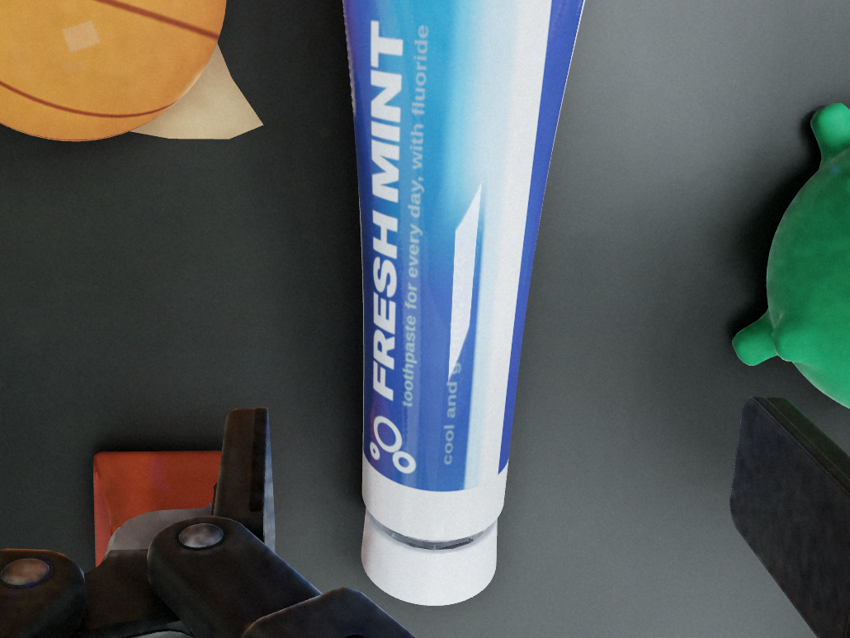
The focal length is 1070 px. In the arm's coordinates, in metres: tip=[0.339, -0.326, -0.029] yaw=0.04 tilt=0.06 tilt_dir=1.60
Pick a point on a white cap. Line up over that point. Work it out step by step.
White cap: pixel (434, 573)
Spot straight below the gripper: (451, 353)
Gap right in the picture ≈ 0.000 m
Gap up in the picture ≈ -0.058 m
Picture right, in the arm's axes = (cos(yaw), sin(yaw)) = (cos(0.04), sin(0.04)) = (0.999, 0.040)
Picture up, in the arm's axes = (-sin(yaw), cos(yaw)) = (-0.040, 0.999)
Move = gap right × picture right + gap up × picture up = 0.000 × (0.999, 0.040) + (-0.058) × (-0.040, 0.999) = (0.002, -0.058) m
New position = tip + move = (0.339, -0.326) + (0.002, -0.058) = (0.341, -0.384) m
Length of the move = √(0.002² + (-0.058)²) = 0.058 m
Lined up already (within 0.02 m)? 0.058 ≥ 0.02, so no
